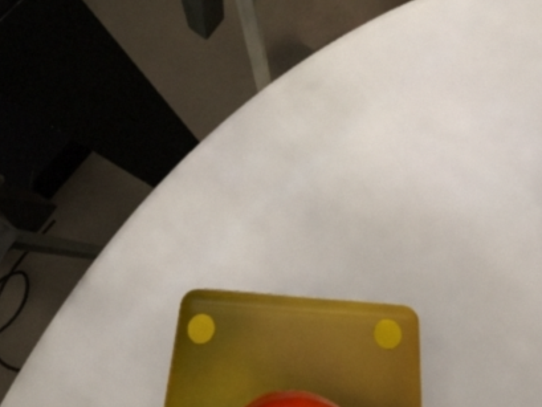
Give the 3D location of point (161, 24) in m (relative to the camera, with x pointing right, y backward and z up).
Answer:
(-0.313, -1.132, 0.517)

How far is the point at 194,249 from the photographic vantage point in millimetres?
221

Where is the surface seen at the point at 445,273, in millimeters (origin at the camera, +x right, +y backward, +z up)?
(92, -203, -36)

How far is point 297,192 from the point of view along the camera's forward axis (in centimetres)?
22.1

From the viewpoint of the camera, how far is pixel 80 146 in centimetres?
101.5

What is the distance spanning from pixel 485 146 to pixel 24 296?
106.4 cm

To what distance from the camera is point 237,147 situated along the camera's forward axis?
0.756 feet

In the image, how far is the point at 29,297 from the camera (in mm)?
1004

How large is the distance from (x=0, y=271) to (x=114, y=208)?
0.295 metres

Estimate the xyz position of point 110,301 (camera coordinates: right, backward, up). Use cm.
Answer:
(-8.2, -22.0, -5.0)

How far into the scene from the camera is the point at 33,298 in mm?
1003

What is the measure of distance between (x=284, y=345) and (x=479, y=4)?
24.0 centimetres

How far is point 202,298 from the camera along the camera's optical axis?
0.124 metres

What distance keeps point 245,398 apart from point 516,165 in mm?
187

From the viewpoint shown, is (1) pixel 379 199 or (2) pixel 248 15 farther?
(2) pixel 248 15

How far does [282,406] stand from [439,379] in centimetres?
14.1

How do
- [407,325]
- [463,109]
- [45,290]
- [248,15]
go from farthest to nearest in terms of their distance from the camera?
1. [45,290]
2. [248,15]
3. [463,109]
4. [407,325]

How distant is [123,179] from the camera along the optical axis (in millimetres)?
1042

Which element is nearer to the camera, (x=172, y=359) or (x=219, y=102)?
(x=172, y=359)

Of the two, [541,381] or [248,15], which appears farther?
[248,15]

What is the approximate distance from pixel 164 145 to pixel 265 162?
25.6 centimetres

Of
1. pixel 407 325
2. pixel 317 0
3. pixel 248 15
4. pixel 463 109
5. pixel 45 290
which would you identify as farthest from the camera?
pixel 317 0

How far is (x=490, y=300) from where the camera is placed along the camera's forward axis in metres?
0.197
